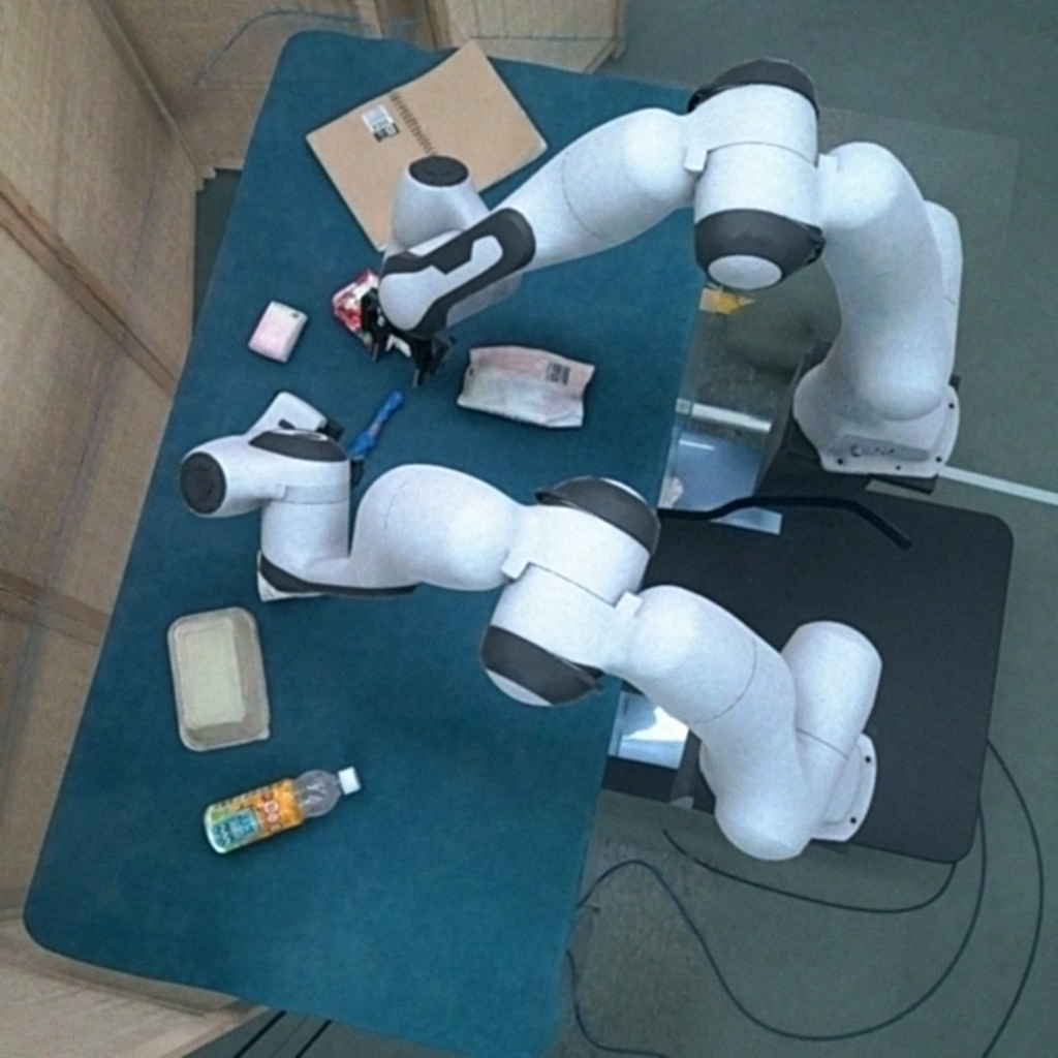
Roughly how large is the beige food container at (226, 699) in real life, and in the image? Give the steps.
Physical span ≈ 18.3 cm
Edge pixels: (209, 611), (227, 745)
Apparent span = √((227 - 209)² + (745 - 611)²) = 135 px
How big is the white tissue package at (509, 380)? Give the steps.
Physical span ≈ 16.8 cm
Edge pixels: (466, 370), (582, 398)
Apparent span = √((582 - 466)² + (398 - 370)²) = 119 px
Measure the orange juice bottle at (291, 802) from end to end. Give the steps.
Physical span ≈ 17.8 cm
Edge pixels: (206, 833), (341, 784)
Apparent span = √((341 - 206)² + (833 - 784)²) = 144 px
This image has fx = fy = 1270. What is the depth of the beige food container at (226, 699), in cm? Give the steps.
Depth = focal length × physical span / apparent span = 1270 × 18.3 / 135 = 172.2 cm
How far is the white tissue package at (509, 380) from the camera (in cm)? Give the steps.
Depth = focal length × physical span / apparent span = 1270 × 16.8 / 119 = 179.3 cm
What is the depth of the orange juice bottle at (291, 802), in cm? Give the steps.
Depth = focal length × physical span / apparent span = 1270 × 17.8 / 144 = 157.0 cm
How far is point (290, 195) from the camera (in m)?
1.877
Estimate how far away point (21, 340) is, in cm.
187.8
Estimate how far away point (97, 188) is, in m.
2.111
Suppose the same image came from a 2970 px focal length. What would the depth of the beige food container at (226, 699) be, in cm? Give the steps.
Depth = focal length × physical span / apparent span = 2970 × 18.3 / 135 = 402.6 cm
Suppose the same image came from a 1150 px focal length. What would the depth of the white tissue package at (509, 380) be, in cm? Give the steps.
Depth = focal length × physical span / apparent span = 1150 × 16.8 / 119 = 162.4 cm
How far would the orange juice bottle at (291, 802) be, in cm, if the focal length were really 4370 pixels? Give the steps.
Depth = focal length × physical span / apparent span = 4370 × 17.8 / 144 = 540.2 cm
